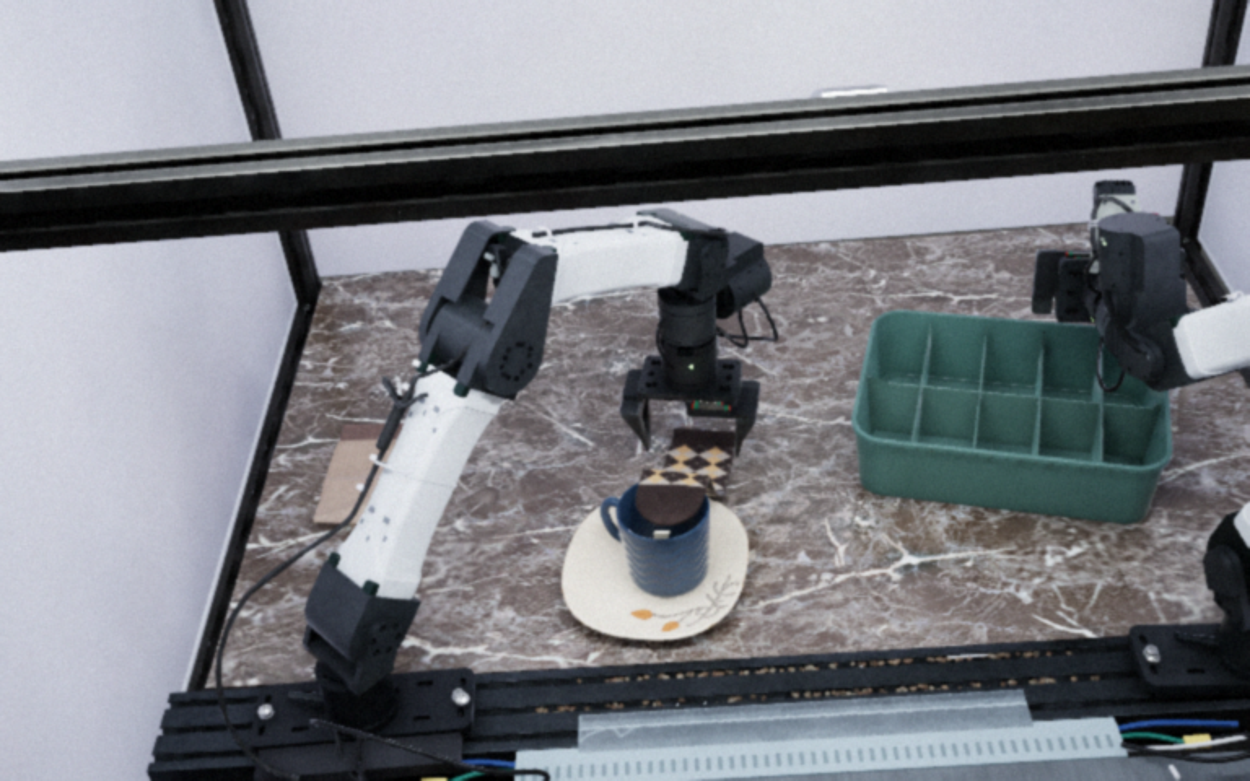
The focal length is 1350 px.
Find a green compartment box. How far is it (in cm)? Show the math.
Location: (917, 422)
Opposite edges: (856, 395), (1171, 432)
Size in the image = √((1171 − 856)² + (432 − 395)²) = 317 px
Actual size ≈ 31.4 cm
Depth = focal length × actual size ÷ size in the image = 1350 × 31.4 ÷ 317 = 133.7 cm
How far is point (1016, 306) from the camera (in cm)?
165.6
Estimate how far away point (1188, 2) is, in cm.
162.6
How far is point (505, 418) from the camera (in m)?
1.56
